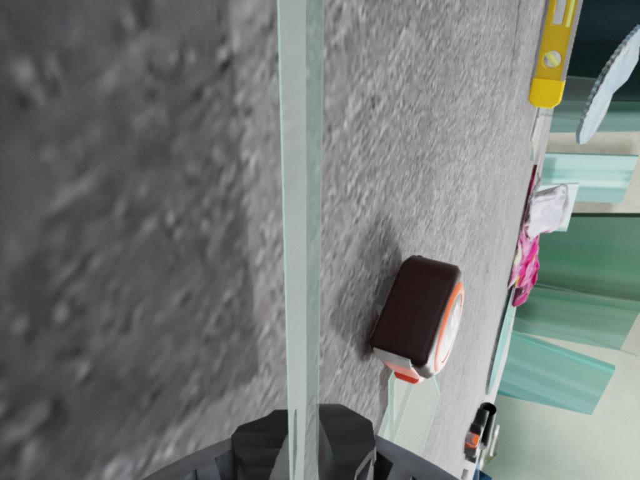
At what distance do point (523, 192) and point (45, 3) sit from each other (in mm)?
985

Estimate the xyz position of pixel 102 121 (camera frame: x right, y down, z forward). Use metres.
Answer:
(-0.040, -0.022, 0.096)

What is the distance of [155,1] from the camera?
10.1 centimetres

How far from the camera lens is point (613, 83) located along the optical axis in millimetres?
769

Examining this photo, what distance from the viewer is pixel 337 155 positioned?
7.58 inches

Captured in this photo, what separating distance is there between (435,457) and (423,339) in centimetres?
50.2

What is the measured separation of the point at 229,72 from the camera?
4.94 inches

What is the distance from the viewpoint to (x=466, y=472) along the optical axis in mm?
1232

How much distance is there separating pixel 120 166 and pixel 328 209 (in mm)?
103

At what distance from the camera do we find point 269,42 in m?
0.138

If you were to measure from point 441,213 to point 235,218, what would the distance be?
25.8 centimetres

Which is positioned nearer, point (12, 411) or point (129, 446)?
point (12, 411)

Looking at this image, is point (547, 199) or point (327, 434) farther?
point (547, 199)

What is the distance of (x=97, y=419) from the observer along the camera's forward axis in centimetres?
11.2

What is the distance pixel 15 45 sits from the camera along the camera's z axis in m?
0.079

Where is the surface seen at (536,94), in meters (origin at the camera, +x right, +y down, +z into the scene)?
(0.282, -0.190, 0.684)

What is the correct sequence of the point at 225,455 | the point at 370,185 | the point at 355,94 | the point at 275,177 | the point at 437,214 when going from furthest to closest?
the point at 437,214 > the point at 370,185 > the point at 355,94 > the point at 275,177 > the point at 225,455
